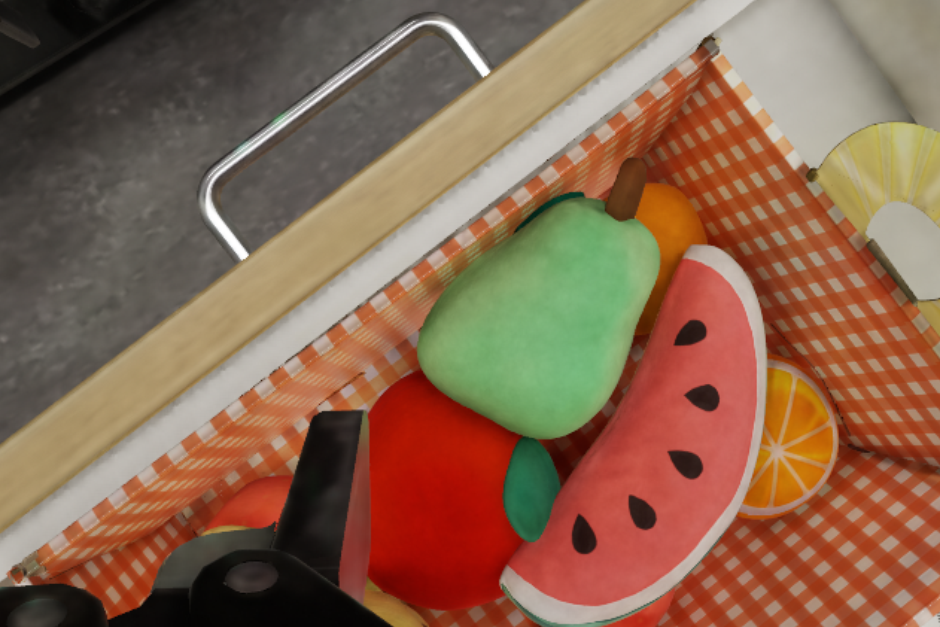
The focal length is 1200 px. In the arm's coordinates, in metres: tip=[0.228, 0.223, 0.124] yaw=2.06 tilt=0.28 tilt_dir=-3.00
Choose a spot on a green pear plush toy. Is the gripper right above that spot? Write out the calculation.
Green pear plush toy: pixel (568, 338)
Spot straight below the gripper: (502, 314)
Gap right in the image ≈ 0.019 m
Gap up in the image ≈ -0.007 m
Image right, in the arm's axes = (cos(yaw), sin(yaw)) = (cos(2.06), sin(2.06)) = (-0.470, 0.883)
Image up, in the arm's axes = (-sin(yaw), cos(yaw)) = (-0.883, -0.470)
Move = gap right × image right + gap up × image up = 0.019 × (-0.470, 0.883) + (-0.007) × (-0.883, -0.470) = (-0.003, 0.020) m
New position = tip + move = (0.228, 0.223) + (-0.003, 0.020) = (0.225, 0.243) m
Distance to move = √((-0.003)² + 0.020²) = 0.02022 m
Lined up (within 0.02 m)? 0.02022 ≥ 0.02, so no
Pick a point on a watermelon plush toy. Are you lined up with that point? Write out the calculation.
Watermelon plush toy: pixel (709, 419)
Spot straight below the gripper: (502, 314)
Gap right in the image ≈ 0.068 m
Gap up in the image ≈ -0.035 m
Image right, in the arm's axes = (cos(yaw), sin(yaw)) = (cos(2.06), sin(2.06)) = (-0.470, 0.883)
Image up, in the arm's axes = (-sin(yaw), cos(yaw)) = (-0.883, -0.470)
Move = gap right × image right + gap up × image up = 0.068 × (-0.470, 0.883) + (-0.035) × (-0.883, -0.470) = (-0.001, 0.076) m
New position = tip + move = (0.228, 0.223) + (-0.001, 0.076) = (0.227, 0.299) m
Distance to move = √((-0.001)² + 0.076²) = 0.076 m
Lined up (within 0.02 m)? 0.076 ≥ 0.02, so no
